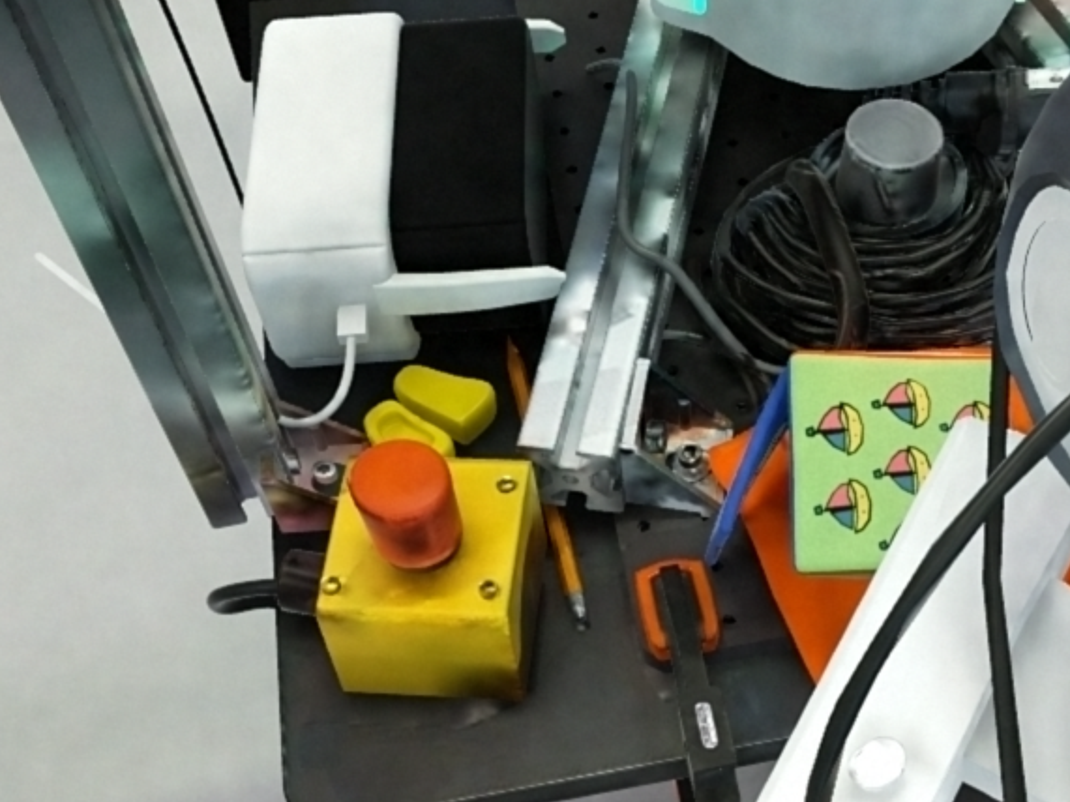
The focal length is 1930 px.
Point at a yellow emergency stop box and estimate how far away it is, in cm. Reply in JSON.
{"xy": [475, 533], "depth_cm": 72.8}
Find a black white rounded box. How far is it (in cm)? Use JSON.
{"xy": [433, 173], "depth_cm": 80.5}
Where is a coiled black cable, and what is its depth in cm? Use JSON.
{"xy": [866, 265], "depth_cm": 79.5}
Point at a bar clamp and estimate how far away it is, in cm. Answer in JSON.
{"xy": [709, 741], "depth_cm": 68.9}
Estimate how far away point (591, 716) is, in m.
0.75
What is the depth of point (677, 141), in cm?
84.8
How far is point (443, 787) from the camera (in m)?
0.73
